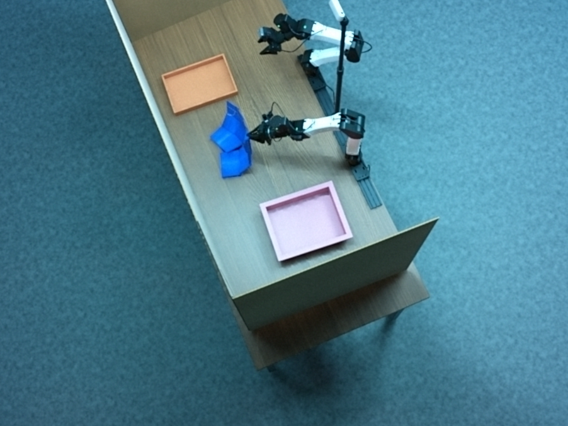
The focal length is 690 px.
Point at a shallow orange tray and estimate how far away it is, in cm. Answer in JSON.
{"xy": [199, 86], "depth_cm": 344.4}
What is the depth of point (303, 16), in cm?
436.0
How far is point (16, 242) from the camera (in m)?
4.101
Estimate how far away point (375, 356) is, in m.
3.749
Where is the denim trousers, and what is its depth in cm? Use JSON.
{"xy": [232, 132], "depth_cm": 333.8}
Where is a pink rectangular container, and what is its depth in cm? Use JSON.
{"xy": [327, 222], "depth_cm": 319.7}
